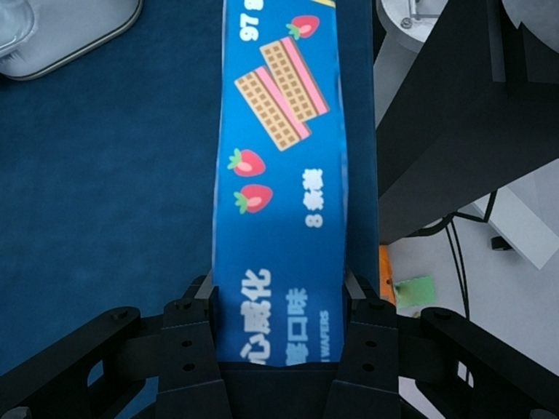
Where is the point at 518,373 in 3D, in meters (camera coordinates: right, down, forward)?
(0.054, 0.037, 0.077)

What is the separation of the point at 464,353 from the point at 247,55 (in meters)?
0.136

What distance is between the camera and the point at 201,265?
0.730ft

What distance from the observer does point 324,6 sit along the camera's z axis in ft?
0.511

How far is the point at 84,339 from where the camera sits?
9.1 centimetres

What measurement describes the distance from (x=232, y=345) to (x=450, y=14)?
1.258 ft

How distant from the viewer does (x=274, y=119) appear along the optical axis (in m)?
0.143

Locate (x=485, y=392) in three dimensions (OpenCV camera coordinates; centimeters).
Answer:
(4.9, 4.3, 8.1)

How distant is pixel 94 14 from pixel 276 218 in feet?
0.740

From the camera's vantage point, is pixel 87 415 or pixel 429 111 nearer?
pixel 87 415

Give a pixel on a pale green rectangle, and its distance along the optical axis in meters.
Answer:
(405,292), 0.887 meters

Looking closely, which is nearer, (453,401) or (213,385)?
(213,385)

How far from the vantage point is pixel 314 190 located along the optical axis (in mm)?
136

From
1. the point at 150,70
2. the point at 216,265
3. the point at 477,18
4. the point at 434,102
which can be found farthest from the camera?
the point at 434,102

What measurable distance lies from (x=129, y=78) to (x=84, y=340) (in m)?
0.224

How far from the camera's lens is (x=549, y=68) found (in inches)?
9.33

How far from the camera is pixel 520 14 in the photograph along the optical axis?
0.810 feet

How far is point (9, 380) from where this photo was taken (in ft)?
0.246
